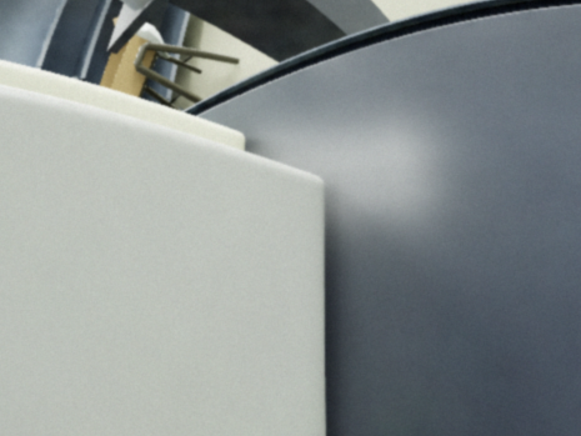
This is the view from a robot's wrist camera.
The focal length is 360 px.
The z-distance from the camera to the point at 131,29 is 30.0 cm.
Measured from the camera, the point at 576,114 is 6.8 cm away.
The point at 369,352 is at a depth of 9.9 cm.
